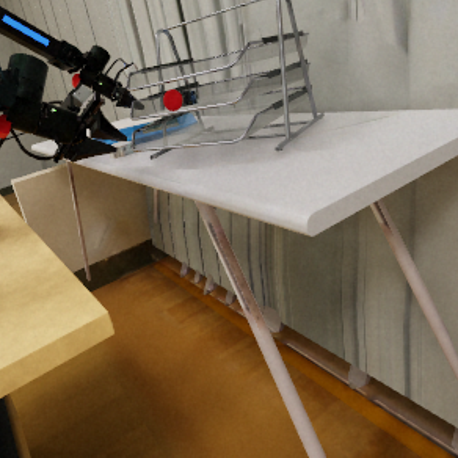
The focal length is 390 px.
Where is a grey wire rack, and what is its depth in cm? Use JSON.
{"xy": [248, 94], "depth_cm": 62.5}
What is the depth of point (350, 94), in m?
0.84
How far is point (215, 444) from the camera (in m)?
0.96
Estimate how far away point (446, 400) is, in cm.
78.7
